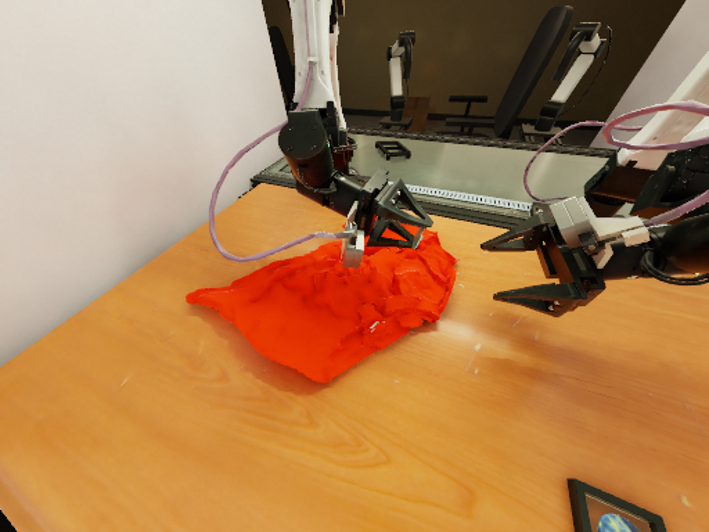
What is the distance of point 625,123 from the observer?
3.101 ft

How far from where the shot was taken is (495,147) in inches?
34.07

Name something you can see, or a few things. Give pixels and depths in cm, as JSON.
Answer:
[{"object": "red garment", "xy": [281, 298], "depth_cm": 40.6}]

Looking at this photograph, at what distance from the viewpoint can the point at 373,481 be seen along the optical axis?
0.251 m

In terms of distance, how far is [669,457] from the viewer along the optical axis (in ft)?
0.832

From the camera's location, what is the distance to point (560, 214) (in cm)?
23.7

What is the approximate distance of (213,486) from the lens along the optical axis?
10.00 inches

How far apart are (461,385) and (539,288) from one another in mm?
161

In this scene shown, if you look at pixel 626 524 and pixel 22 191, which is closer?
pixel 626 524

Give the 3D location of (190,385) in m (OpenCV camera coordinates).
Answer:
(-0.237, 0.173, 0.328)

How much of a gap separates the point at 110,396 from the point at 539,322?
0.658 meters

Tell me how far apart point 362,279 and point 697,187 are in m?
0.402

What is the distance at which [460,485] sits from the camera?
246mm

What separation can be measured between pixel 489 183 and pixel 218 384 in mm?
817

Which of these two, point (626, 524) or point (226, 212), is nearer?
point (626, 524)

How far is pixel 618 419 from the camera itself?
279 mm

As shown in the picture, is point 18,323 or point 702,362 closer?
point 702,362

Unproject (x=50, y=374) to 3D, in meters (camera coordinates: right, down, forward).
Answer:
(-0.466, 0.167, 0.348)
